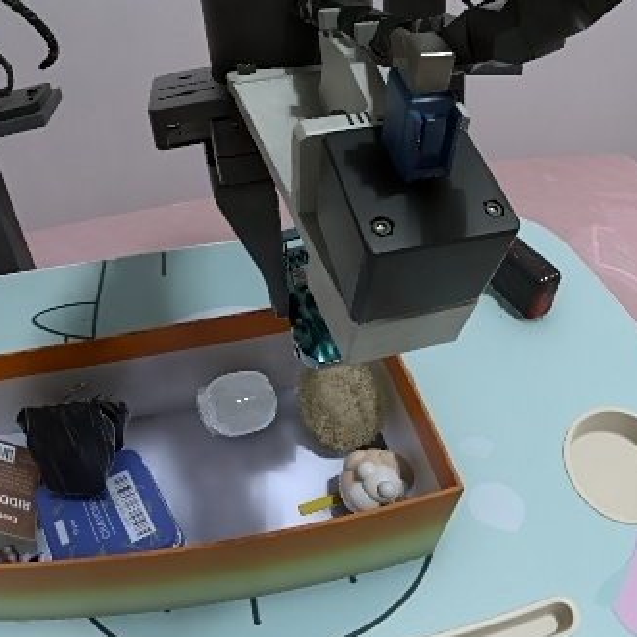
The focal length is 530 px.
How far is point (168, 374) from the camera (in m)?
0.29
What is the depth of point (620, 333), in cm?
32.3
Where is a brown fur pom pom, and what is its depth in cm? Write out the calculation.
Location: (353, 389)
Endpoints: (302, 416), (382, 391)
Apparent size = sqrt((382 - 302)^2 + (416 - 391)^2) = 84 px
Actual size: about 4.4 cm
Distance from the camera = focal length * actual size / apparent size = 530 * 4.4 / 84 = 27.8 cm
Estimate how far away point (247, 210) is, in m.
0.17
